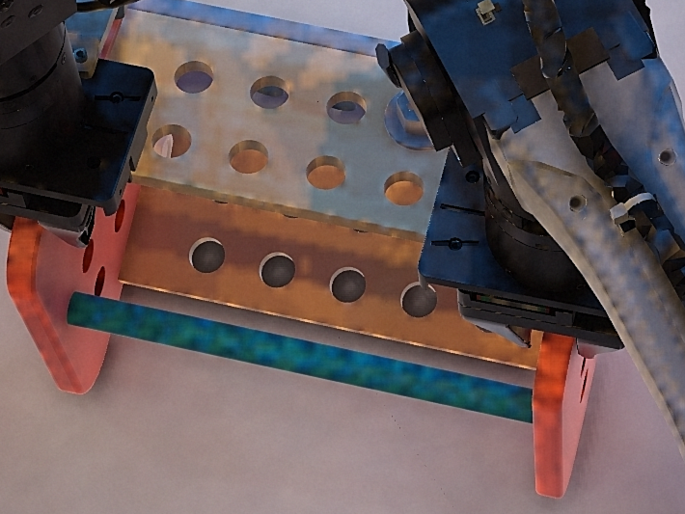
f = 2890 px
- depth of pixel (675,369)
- 0.91 m
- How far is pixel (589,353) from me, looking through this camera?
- 1.19 m
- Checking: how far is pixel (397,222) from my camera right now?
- 1.24 m
